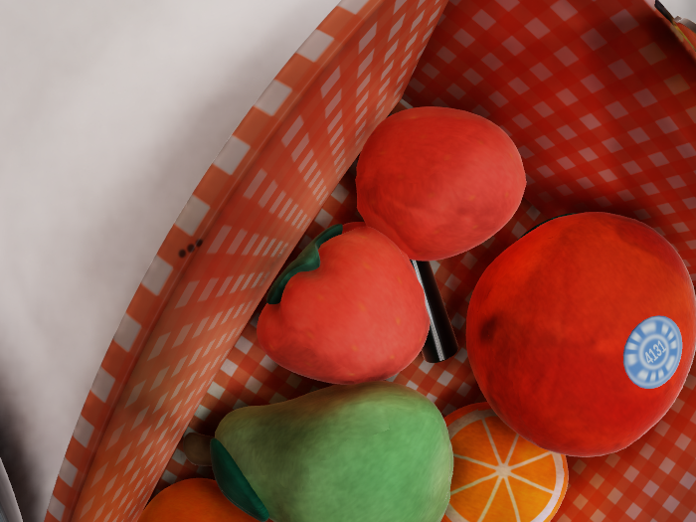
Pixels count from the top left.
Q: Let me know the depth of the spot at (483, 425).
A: Estimated at 14.5 centimetres.
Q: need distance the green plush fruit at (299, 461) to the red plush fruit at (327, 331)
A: About 3.6 centimetres apart.
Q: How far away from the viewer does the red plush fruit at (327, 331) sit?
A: I'd estimate 11.2 centimetres.
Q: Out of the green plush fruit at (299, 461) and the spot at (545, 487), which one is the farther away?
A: Looks like the spot at (545, 487).
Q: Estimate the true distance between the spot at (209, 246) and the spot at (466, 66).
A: ~9.8 centimetres
